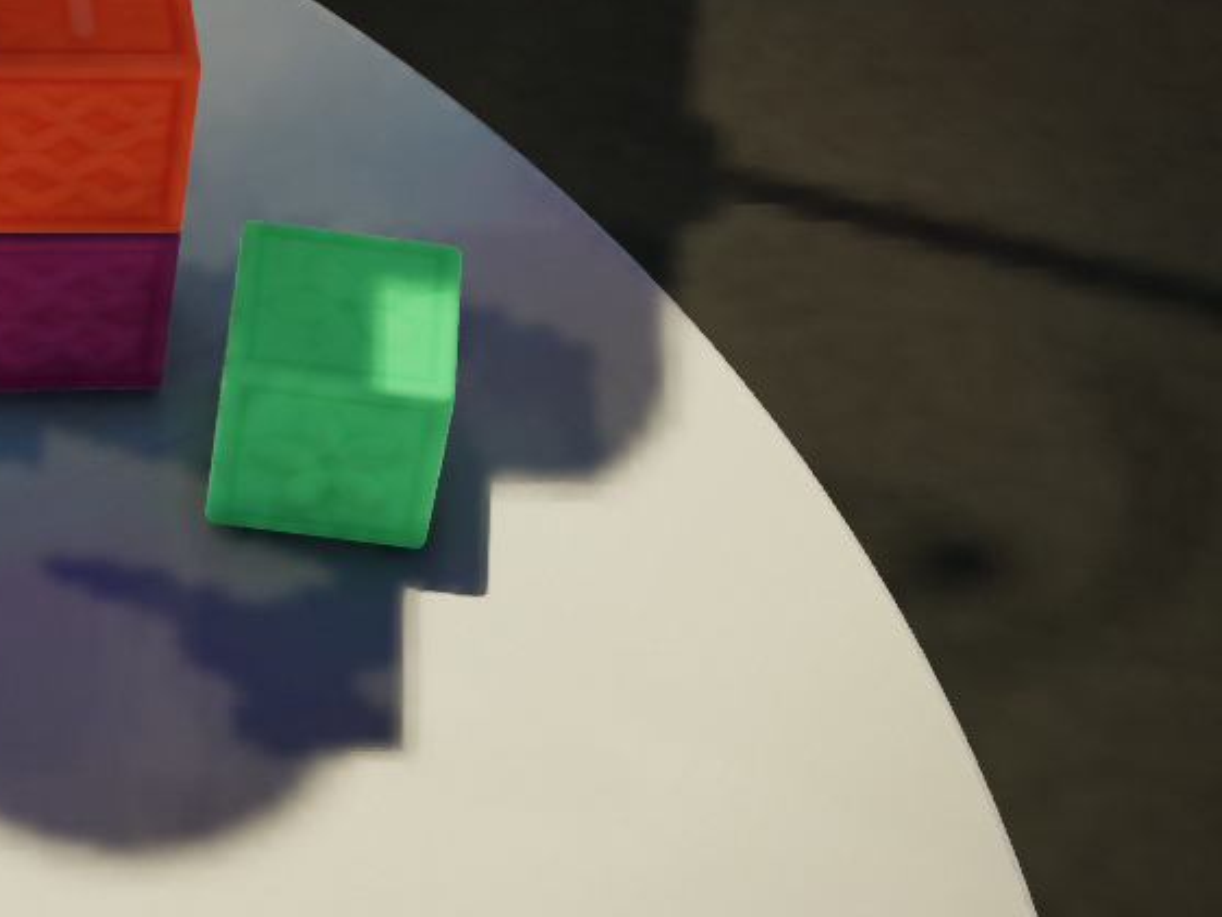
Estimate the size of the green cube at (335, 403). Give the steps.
Actual span ≈ 7.4 cm
Opposite edges: (319, 535), (357, 233)
Span in the image = √((357 − 319)² + (535 − 233)²) = 304 px
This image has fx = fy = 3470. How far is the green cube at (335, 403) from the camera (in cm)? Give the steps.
Depth = focal length × actual span / span in the image = 3470 × 7.4 / 304 = 84.5 cm
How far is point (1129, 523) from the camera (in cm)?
190.7
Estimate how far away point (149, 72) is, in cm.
79.8
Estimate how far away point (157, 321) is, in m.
0.855
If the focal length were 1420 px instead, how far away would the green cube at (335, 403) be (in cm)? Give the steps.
Depth = focal length × actual span / span in the image = 1420 × 7.4 / 304 = 34.6 cm
